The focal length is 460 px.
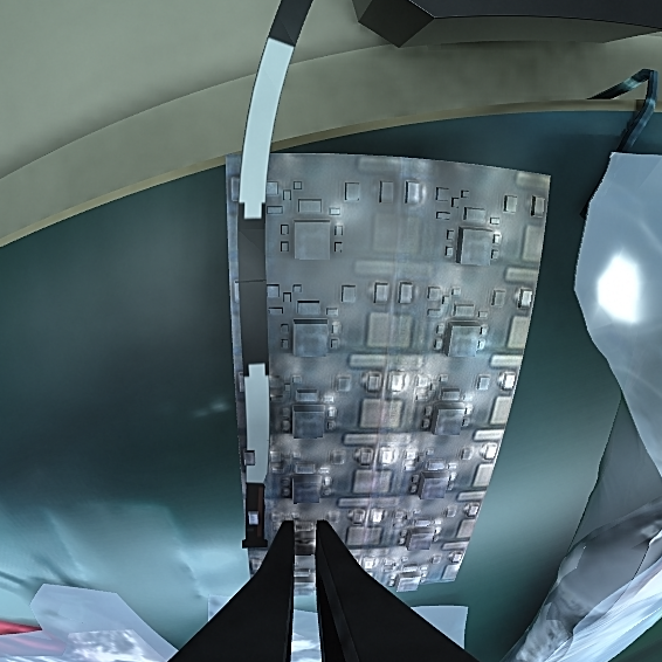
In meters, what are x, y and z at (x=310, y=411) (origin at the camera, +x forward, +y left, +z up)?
(0.109, 0.005, -0.019)

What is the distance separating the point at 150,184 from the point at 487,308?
0.101m

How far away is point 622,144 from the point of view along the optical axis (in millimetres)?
132

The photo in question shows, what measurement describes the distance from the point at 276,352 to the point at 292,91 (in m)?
0.821

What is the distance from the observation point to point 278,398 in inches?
4.27

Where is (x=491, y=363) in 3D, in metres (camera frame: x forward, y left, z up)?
(0.111, -0.041, -0.008)

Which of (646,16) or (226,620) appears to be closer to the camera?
(226,620)

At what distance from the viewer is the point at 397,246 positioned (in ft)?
0.321

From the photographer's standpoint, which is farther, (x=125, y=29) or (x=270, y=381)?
(x=125, y=29)

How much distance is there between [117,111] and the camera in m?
0.751

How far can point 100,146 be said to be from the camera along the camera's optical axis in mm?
771

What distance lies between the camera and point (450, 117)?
0.422 feet

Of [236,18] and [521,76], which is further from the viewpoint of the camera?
[521,76]

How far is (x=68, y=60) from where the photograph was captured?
692 mm

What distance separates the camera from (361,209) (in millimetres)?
94

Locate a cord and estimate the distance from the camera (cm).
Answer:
(629, 85), 13.8 cm

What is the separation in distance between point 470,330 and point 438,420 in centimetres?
2.5
